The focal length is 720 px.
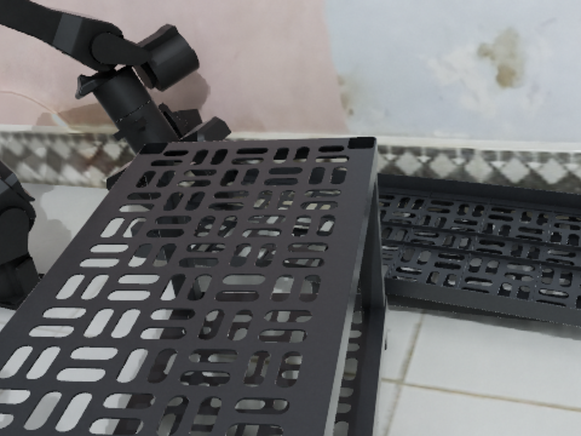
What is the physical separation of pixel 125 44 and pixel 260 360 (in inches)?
16.10

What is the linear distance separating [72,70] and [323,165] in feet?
1.952

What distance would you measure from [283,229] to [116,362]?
6.32 inches

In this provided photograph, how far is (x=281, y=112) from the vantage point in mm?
977

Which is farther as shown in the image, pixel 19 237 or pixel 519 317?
pixel 19 237

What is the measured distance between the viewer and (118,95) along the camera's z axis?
2.858 feet

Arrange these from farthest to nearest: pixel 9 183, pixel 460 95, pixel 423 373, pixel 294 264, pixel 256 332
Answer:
pixel 460 95 > pixel 9 183 > pixel 294 264 > pixel 423 373 > pixel 256 332

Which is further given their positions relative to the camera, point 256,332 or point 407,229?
point 407,229

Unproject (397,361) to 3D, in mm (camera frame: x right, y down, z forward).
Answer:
(108, 144, 720)

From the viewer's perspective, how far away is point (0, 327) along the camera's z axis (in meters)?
0.853

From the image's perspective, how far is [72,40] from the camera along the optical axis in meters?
0.813

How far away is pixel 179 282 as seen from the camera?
73.6cm

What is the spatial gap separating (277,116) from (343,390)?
1.391 ft

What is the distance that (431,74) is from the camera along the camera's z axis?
34.65 inches

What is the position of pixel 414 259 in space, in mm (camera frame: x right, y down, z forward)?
(137, 46, 790)

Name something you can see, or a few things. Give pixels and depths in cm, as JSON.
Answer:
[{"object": "black perforated rack", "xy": [471, 191], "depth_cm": 89.1}]

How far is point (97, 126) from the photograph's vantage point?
3.597 ft

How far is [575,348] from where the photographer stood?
0.704 m
